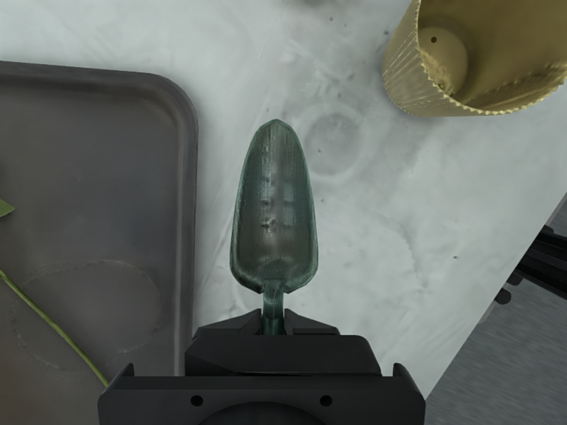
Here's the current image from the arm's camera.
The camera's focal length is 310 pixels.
Farther one, the green trowel at (273,210) or the spot at (231,203)?
1: the green trowel at (273,210)
2: the spot at (231,203)
2
I want to know how far the green trowel at (273,210) is from the spot at (231,203).
1: 6.9 cm
2: 10.5 cm
2
Quick one: depth of the spot at (223,138)?
1: 53.7 cm
2: 27.0 cm
2
Say which is more distant from the camera: the spot at (323,19) or the spot at (90,298).
1: the spot at (90,298)
2: the spot at (323,19)
1
Given 58 cm, is the spot at (112,254) nearer the camera than that?
1: Yes
2: No
1
Compute the depth of the spot at (520,205) in camera coordinates.
1: 16.1 cm
2: 27.9 cm
2
How far back from the lens is the spot at (32,29)?
1: 13.2 cm
2: 49.7 cm
3: 25.6 cm
4: 6.8 cm
3
Based on this photo, what's the distance between the spot at (90,298) and the spot at (520,205)?
1: 40.5 cm
2: 79.0 cm
1
